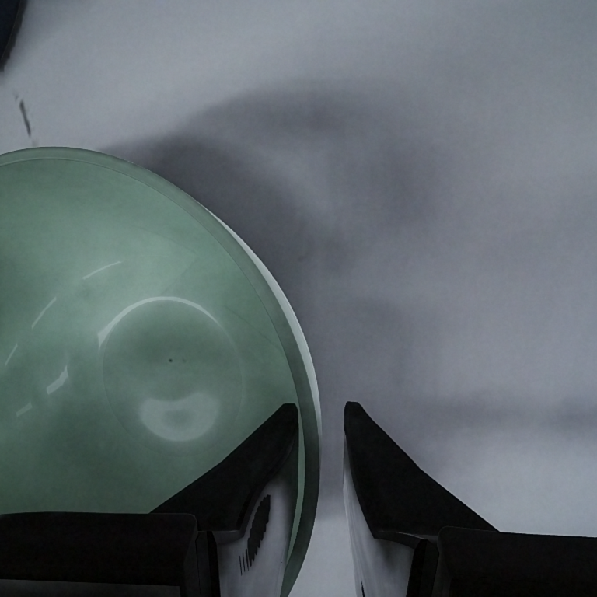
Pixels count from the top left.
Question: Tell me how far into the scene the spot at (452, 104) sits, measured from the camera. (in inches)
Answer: 5.8 inches or so.

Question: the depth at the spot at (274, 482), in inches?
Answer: Depth: 3.5 inches.

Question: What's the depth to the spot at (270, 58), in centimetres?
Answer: Roughly 16.2 centimetres from the viewpoint.

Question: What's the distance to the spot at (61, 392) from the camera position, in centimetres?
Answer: Somewhere near 18.7 centimetres.

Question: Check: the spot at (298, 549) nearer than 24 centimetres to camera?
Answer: yes

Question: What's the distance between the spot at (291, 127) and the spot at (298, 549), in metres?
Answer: That's roughly 0.116 metres.

